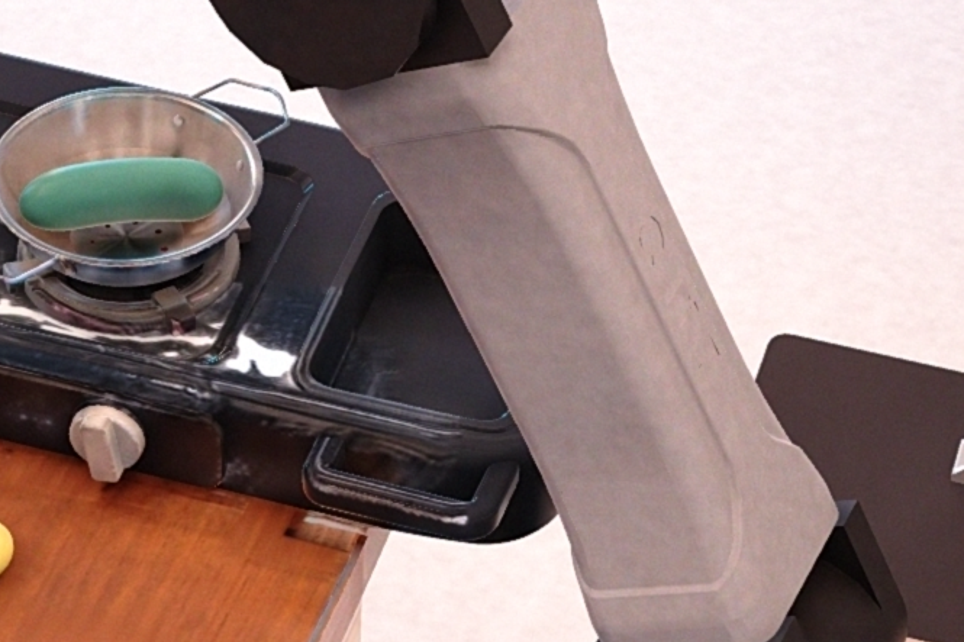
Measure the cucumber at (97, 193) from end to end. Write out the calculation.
Physical size ≈ 7.3 cm
Edge pixels: (19, 200), (222, 184)
Apparent size = sqrt((222 - 19)^2 + (200 - 184)^2) = 204 px
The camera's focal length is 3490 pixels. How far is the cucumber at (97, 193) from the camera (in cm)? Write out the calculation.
Distance = focal length * physical size / apparent size = 3490 * 7.3 / 204 = 124.9 cm
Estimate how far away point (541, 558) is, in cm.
221.6
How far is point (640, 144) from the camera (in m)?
0.92
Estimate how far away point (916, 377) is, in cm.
129.4
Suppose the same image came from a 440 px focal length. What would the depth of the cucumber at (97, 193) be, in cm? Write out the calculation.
Distance = focal length * physical size / apparent size = 440 * 7.3 / 204 = 15.7 cm
